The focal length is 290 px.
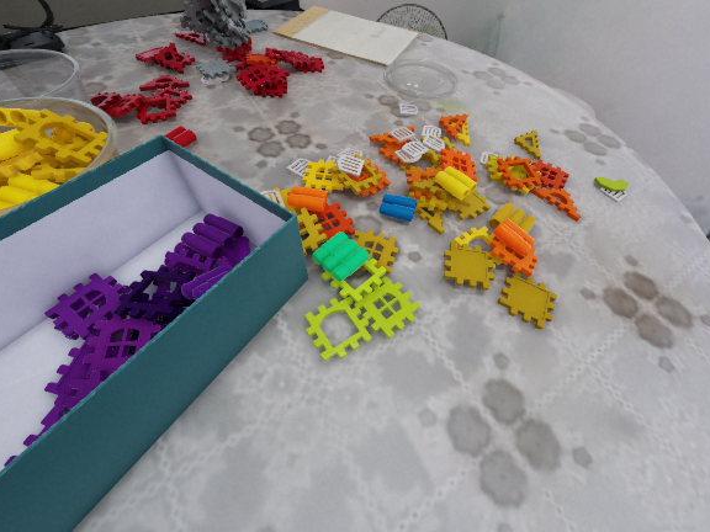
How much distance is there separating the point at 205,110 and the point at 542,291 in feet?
1.795

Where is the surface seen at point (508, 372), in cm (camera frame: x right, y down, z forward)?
(14.5, 10.0, 26.7)

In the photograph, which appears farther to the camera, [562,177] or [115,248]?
[562,177]

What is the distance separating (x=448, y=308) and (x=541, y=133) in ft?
1.300

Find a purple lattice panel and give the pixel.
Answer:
(111, 302)

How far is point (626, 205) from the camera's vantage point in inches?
15.69

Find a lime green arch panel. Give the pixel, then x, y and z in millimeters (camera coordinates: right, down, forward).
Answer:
(356,312), at (3, 46, 288)

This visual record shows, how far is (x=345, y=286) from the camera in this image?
0.296 m

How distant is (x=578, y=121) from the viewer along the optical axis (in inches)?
20.22

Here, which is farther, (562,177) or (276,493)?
(562,177)

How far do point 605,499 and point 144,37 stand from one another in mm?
964

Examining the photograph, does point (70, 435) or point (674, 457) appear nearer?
point (70, 435)

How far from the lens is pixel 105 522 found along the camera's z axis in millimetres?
206

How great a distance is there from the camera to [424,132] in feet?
1.537

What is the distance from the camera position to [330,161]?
0.401 m

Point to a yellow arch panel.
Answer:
(84,129)

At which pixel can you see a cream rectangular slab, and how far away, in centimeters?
(344, 26), 67.3 centimeters

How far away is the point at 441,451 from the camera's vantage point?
23.2cm

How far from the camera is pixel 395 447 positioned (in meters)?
0.233

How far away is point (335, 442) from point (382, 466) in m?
0.040

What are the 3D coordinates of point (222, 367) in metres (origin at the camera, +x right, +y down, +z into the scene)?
(-0.113, 0.088, 0.258)
